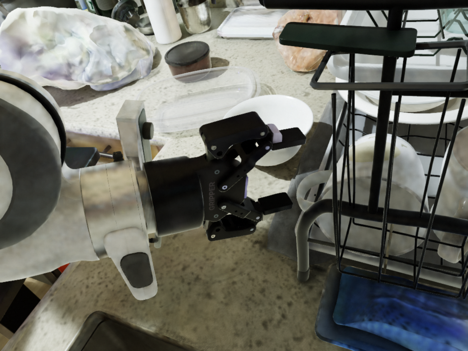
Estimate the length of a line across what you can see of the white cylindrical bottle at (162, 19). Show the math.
Actual size ≈ 7.3 cm
Endpoints: (150, 23), (176, 16)
Apparent size = √((176 - 150)² + (23 - 16)²) = 27 px
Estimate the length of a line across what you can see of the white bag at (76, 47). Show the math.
Actual size ≈ 17.8 cm
Endpoints: (73, 89), (80, 9)
Apparent size = √((80 - 73)² + (89 - 9)²) = 80 px
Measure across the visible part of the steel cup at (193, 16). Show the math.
Actual size ≈ 8.2 cm
Endpoints: (180, 16), (210, 16)
Apparent size = 210 - 180 = 30 px
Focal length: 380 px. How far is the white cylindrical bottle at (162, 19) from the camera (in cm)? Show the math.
Depth = focal length × actual size / apparent size = 380 × 7.3 / 27 = 102.7 cm
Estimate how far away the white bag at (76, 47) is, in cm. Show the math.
Depth = focal length × actual size / apparent size = 380 × 17.8 / 80 = 84.5 cm
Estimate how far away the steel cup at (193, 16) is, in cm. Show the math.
Depth = focal length × actual size / apparent size = 380 × 8.2 / 30 = 103.9 cm
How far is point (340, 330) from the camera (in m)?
0.351
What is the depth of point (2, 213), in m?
0.212
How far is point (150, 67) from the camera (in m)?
0.942
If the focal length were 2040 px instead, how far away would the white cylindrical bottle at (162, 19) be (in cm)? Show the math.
Depth = focal length × actual size / apparent size = 2040 × 7.3 / 27 = 551.6 cm
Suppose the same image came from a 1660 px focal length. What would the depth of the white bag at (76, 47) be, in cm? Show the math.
Depth = focal length × actual size / apparent size = 1660 × 17.8 / 80 = 369.4 cm
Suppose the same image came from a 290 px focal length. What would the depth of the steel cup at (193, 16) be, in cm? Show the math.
Depth = focal length × actual size / apparent size = 290 × 8.2 / 30 = 79.3 cm
